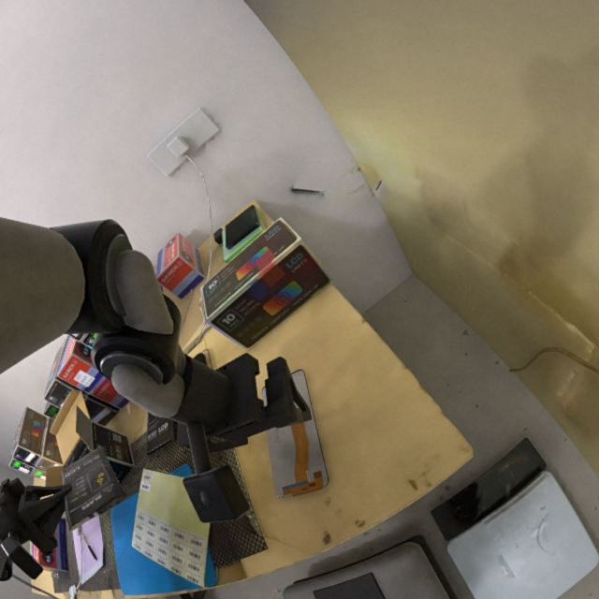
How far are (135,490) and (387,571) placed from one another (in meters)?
0.653

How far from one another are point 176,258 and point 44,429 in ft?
2.727

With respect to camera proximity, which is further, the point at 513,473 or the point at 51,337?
the point at 513,473

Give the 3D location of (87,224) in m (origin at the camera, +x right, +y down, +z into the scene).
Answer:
(-0.111, -0.039, 0.121)

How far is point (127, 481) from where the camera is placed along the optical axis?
1.448 feet

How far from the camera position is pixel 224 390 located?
0.231 metres

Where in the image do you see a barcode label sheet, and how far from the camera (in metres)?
(165,513), 0.346 metres

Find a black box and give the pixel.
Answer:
(28,422)

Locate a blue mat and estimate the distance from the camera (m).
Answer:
(134, 566), 0.301 m

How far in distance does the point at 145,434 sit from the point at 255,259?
0.422m

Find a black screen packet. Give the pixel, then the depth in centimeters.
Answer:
[91, 498], 22.3 centimeters

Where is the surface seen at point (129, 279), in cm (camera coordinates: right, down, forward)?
(-8.6, -1.0, 13.1)

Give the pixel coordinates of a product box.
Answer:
[270, 275]

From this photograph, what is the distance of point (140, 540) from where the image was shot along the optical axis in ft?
1.088

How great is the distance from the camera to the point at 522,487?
1.792 feet

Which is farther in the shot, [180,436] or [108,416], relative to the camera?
[108,416]

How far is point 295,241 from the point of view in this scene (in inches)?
15.45

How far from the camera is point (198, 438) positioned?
20.3 centimetres

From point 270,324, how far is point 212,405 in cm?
23.9

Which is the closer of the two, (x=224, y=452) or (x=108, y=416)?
(x=224, y=452)

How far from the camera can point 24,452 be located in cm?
56.3

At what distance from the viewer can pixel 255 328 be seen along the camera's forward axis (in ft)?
1.457
